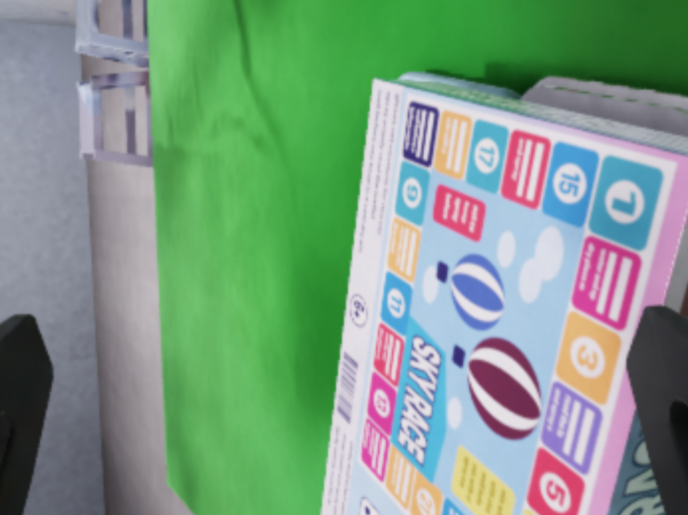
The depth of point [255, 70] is 43.4 centimeters.
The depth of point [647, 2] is 19.0 centimeters.
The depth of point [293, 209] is 39.7 centimeters.
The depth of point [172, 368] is 66.6 centimeters.
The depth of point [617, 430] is 15.4 centimeters.
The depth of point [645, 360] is 11.0 centimeters.
